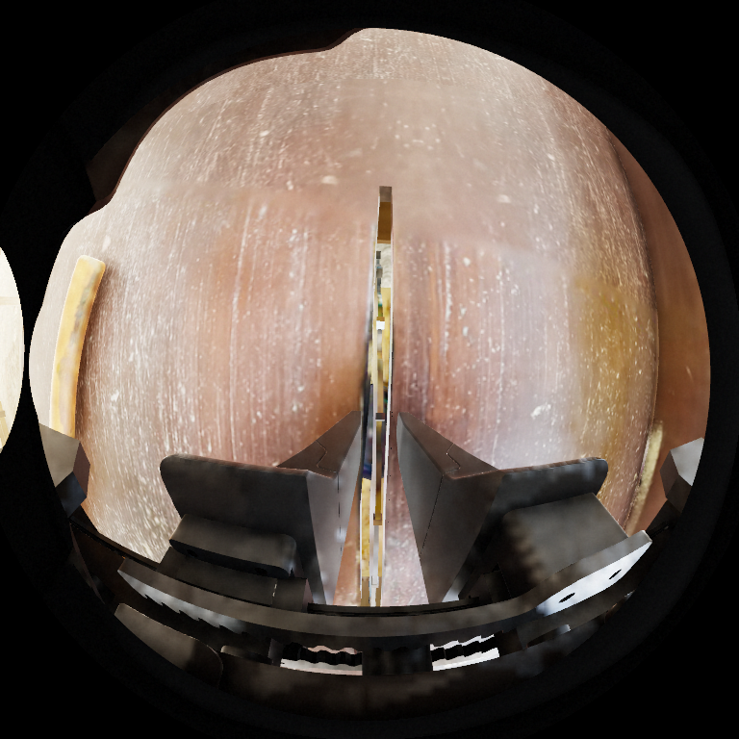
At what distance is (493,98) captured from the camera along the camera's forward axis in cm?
11.7

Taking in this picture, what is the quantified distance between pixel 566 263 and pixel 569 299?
22 mm

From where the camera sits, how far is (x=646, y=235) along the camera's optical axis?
0.377 feet

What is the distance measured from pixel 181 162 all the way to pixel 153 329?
12.1cm

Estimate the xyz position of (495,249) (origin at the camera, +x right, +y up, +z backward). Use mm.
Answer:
(64, 61, -121)

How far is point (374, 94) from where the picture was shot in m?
0.118

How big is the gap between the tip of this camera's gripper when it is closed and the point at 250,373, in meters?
0.065

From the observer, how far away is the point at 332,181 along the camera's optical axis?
12.1 centimetres

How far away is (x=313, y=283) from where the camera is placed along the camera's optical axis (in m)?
0.122

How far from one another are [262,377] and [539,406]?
0.457ft

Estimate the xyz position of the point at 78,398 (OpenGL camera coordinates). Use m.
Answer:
(-0.224, -0.023, -0.126)

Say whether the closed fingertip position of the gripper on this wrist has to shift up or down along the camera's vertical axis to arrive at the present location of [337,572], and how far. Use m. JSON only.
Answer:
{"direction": "down", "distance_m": 0.037}

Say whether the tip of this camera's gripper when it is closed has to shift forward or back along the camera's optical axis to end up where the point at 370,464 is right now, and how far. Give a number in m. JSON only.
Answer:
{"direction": "forward", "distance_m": 0.087}

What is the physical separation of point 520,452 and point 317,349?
0.114 metres

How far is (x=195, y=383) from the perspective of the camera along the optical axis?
12.4cm

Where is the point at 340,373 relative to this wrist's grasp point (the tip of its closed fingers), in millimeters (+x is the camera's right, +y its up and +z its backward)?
(-17, 20, -11)

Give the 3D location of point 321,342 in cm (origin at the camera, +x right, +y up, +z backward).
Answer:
(-2.2, 1.2, -12.3)

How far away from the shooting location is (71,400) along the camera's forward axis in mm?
115

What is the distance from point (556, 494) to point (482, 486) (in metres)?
0.015

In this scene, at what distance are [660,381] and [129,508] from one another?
390 mm

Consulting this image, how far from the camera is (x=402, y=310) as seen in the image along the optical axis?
0.401 ft

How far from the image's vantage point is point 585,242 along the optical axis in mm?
120
